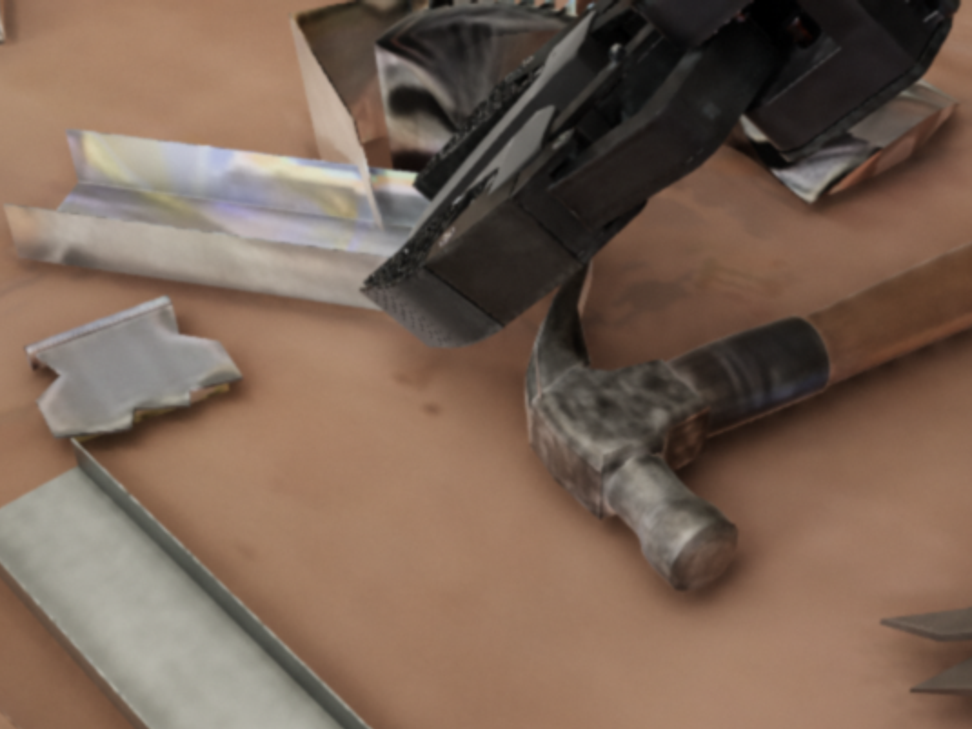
(1) Tell me if the small metal scrap @ (146, 353) is wider than 20 mm.
Solution: Yes
(2) Depth estimate for the small metal scrap @ (146, 353), please. Answer in millimeters.
Solution: 444
